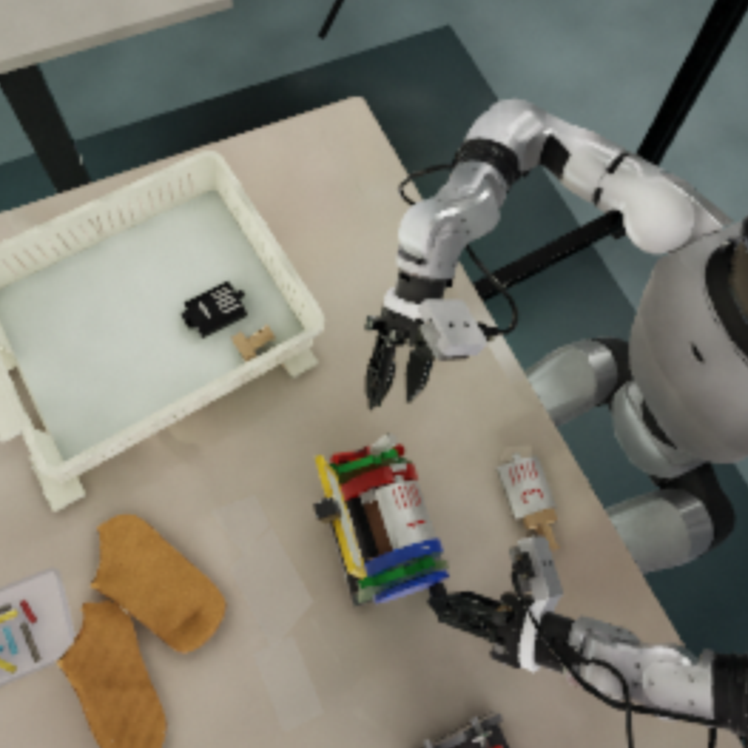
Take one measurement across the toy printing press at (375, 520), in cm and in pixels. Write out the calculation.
True size ≈ 14.8 cm
Opposite edges: (352, 452), (402, 597)
Apparent size = √((402 - 352)² + (597 - 452)²) = 153 px
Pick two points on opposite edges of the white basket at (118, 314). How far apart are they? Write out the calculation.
True size ≈ 28.5 cm
Opposite edges: (68, 210), (184, 417)
Apparent size = √((184 - 68)² + (417 - 210)²) = 237 px
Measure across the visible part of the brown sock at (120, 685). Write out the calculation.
True size ≈ 7.0 cm
Opposite edges: (79, 701), (148, 676)
Apparent size = √((148 - 79)² + (701 - 676)²) = 73 px
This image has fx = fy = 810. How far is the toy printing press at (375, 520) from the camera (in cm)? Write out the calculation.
Depth = focal length · true size / apparent size = 810 · 14.8 / 153 = 78.4 cm
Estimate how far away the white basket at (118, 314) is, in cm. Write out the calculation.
Depth = focal length · true size / apparent size = 810 · 28.5 / 237 = 97.4 cm
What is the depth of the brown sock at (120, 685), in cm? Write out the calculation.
Depth = focal length · true size / apparent size = 810 · 7.0 / 73 = 77.7 cm
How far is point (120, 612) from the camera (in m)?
0.841
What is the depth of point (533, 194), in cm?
208.4
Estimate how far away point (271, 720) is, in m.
0.824
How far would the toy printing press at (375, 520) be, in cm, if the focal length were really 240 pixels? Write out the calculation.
Depth = focal length · true size / apparent size = 240 · 14.8 / 153 = 23.2 cm
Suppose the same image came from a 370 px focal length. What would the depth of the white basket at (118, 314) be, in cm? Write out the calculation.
Depth = focal length · true size / apparent size = 370 · 28.5 / 237 = 44.5 cm
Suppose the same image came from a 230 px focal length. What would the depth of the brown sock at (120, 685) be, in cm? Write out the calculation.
Depth = focal length · true size / apparent size = 230 · 7.0 / 73 = 22.1 cm
